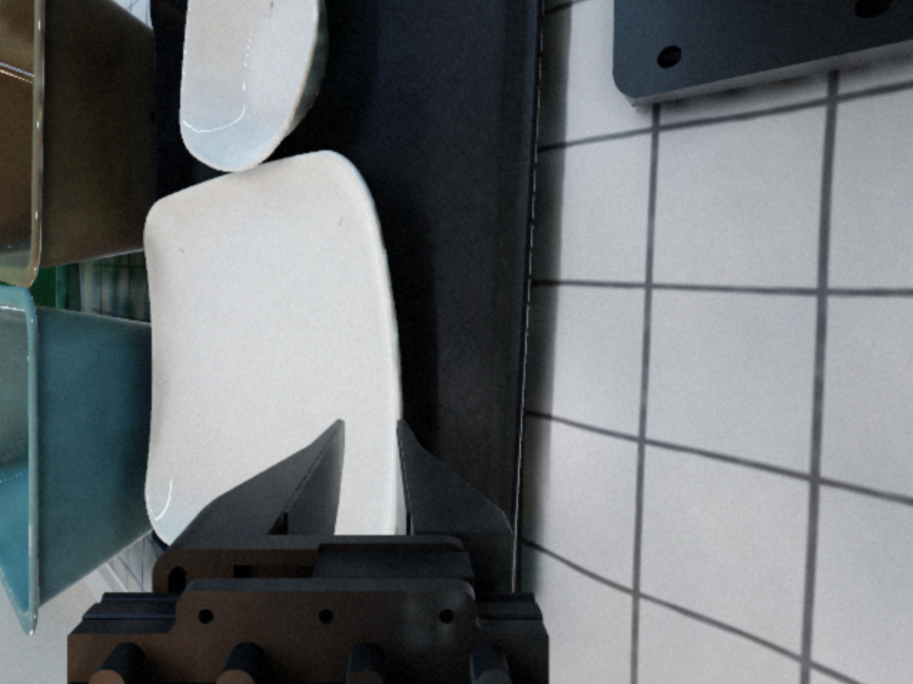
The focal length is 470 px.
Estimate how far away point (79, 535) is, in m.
0.318
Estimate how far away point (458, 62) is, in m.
0.185
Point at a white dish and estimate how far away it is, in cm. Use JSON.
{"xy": [268, 72], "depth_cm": 26.6}
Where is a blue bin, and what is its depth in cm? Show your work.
Position in the image: (39, 511)
Endpoints: (58, 309), (60, 593)
Span in pixels = sqrt((60 - 58)^2 + (593 - 309)^2) = 284 px
Actual span: about 18.8 cm
Distance from the camera = focal length * actual span / span in pixels = 470 * 18.8 / 284 = 31.1 cm
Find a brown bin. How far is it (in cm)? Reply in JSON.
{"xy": [50, 67], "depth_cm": 29.3}
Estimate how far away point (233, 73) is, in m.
0.282
